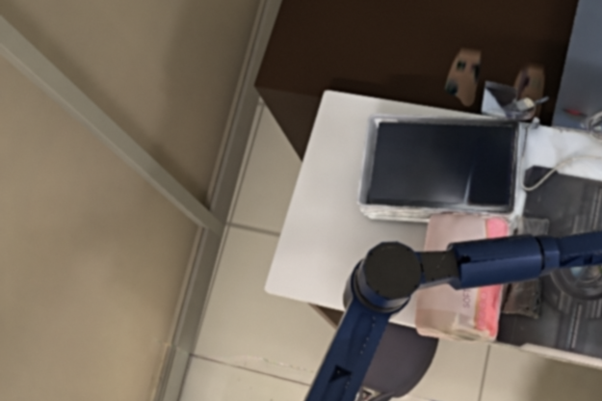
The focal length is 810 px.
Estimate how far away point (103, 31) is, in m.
1.707
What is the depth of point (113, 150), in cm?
180.3
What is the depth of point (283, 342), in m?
2.285
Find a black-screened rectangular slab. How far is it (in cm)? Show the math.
Location: (437, 164)
Edges: (373, 161), (513, 169)
Size in the image = sqrt((513 - 373)^2 + (169 - 161)^2) = 140 px
Actual size: about 24.2 cm
Depth = focal length * actual size / size in the image = 810 * 24.2 / 140 = 140.0 cm
